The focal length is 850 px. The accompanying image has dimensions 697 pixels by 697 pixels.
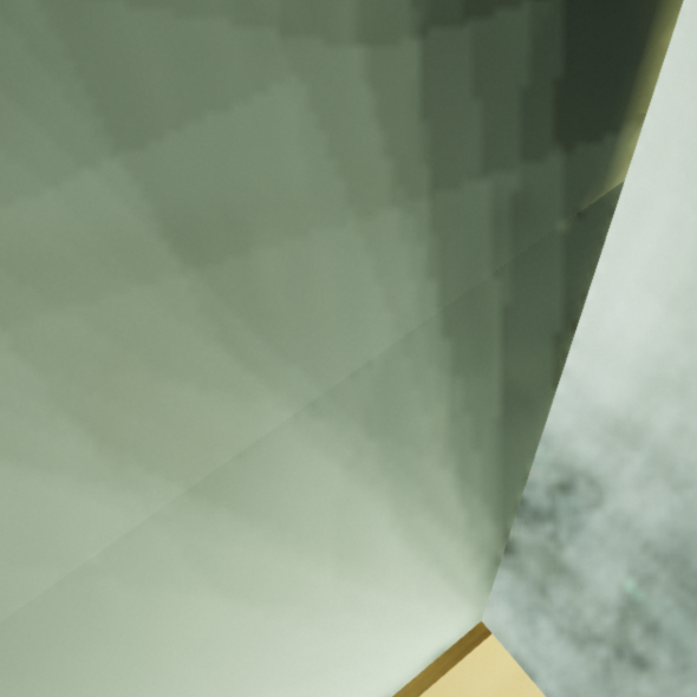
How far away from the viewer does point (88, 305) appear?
403 millimetres

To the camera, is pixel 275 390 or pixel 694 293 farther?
pixel 694 293

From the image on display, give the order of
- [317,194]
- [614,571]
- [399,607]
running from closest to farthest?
[317,194] → [614,571] → [399,607]

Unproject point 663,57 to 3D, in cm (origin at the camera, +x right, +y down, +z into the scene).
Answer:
(22.5, -20.8, 60.8)

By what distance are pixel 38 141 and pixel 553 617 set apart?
149.1 cm

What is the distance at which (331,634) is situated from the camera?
1.19m

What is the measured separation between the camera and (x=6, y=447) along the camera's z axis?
43.8 centimetres

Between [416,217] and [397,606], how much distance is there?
3.082 feet

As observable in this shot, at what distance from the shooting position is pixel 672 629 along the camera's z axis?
1.17 meters

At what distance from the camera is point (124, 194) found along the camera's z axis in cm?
37.0

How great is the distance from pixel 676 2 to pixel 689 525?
61.6cm

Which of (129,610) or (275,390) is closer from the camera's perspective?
(275,390)

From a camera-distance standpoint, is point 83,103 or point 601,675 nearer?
point 83,103

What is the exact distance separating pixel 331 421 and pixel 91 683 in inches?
12.67

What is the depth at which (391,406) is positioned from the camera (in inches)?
29.11

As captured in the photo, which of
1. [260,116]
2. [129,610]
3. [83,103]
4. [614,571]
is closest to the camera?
[83,103]

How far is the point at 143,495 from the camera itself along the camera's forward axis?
56.6 centimetres

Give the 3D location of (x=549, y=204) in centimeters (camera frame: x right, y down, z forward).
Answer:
(15.6, -11.1, 65.9)

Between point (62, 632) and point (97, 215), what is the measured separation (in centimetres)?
39.1

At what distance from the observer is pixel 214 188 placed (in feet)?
1.32

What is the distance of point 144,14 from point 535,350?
64.5 centimetres

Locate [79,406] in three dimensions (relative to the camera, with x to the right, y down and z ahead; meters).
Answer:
(-0.144, 0.031, 0.454)

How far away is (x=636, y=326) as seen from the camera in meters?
0.83
